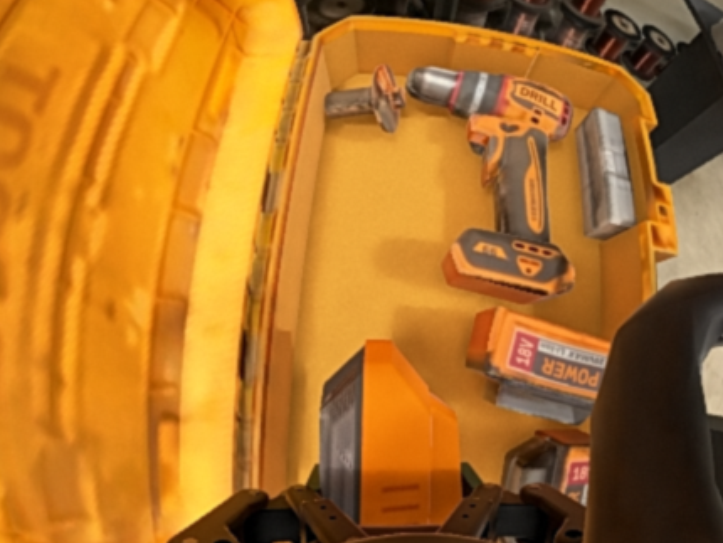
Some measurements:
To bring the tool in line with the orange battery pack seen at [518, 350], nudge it right.
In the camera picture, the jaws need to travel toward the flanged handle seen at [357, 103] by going up.
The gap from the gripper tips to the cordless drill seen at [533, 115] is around 316 mm.
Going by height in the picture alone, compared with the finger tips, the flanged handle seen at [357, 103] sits higher.
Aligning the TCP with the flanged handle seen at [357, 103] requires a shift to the left.
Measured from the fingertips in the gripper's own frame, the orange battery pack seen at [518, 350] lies 90 mm right, 70 mm up and 53 mm forward.
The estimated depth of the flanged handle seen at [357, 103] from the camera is 310 mm.
